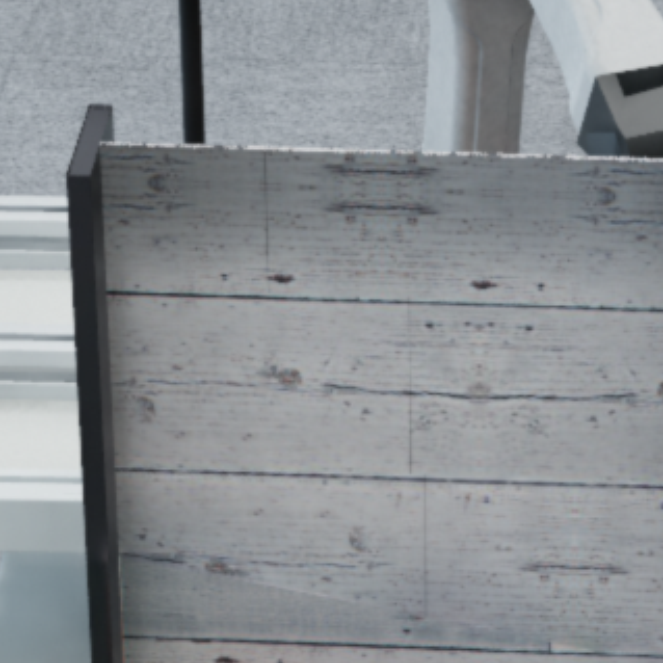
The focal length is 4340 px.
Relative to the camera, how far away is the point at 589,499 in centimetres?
231.6

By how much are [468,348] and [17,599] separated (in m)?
0.851

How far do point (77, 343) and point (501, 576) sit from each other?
0.270 meters

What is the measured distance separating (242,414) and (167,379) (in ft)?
0.145

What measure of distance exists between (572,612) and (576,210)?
243mm

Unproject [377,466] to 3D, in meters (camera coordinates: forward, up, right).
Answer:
(2.319, -0.072, 0.024)

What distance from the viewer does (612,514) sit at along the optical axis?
2.319 metres

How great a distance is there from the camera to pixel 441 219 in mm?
2245

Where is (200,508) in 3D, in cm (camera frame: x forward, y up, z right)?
(234.2, -9.5, -7.1)

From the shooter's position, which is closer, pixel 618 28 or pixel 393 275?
pixel 393 275

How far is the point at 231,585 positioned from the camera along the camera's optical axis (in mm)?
2363

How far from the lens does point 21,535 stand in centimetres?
277.9

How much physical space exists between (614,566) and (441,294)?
0.614 feet

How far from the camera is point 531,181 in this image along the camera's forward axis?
87.80 inches

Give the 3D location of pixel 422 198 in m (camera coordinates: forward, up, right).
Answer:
(2.241, 0.069, 0.047)

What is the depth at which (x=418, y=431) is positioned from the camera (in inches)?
90.79

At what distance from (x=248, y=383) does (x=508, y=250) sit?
0.161 metres

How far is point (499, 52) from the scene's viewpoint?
8.602 feet

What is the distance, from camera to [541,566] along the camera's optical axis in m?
2.338
